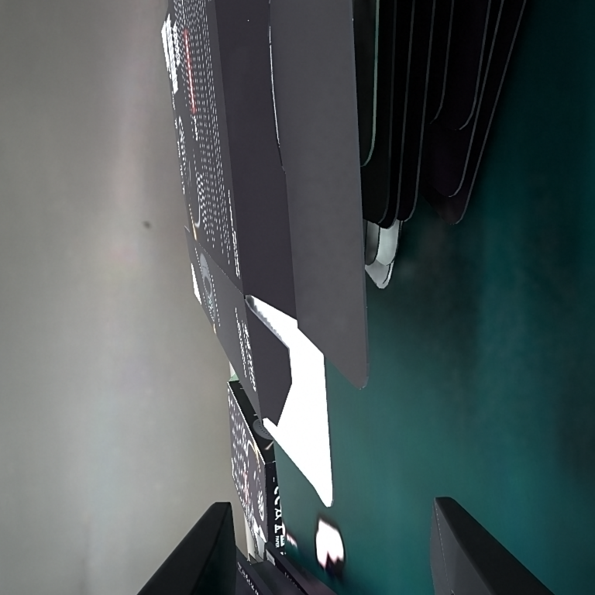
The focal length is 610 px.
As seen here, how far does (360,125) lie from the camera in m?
0.105

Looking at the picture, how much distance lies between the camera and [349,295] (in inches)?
3.72

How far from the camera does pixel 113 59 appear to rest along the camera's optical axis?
2.755ft

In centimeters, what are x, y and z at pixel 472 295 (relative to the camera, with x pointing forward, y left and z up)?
(13.2, -3.8, 0.0)

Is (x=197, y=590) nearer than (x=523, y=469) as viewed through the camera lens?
Yes

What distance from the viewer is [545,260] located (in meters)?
0.108

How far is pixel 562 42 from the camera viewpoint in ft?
0.324

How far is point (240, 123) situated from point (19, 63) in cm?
79.8

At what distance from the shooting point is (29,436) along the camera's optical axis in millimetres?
800

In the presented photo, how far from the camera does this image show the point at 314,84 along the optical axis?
98 mm

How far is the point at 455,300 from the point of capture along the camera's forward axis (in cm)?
13.9

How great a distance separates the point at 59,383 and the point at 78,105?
0.373m

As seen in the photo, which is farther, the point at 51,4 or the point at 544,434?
the point at 51,4

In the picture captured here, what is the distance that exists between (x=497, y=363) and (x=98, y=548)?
82.4 centimetres

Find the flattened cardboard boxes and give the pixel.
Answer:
(232,81)

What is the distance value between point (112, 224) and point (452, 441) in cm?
75.8

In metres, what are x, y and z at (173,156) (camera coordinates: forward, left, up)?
(0.857, 0.174, 0.197)

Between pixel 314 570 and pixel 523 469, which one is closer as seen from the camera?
pixel 523 469
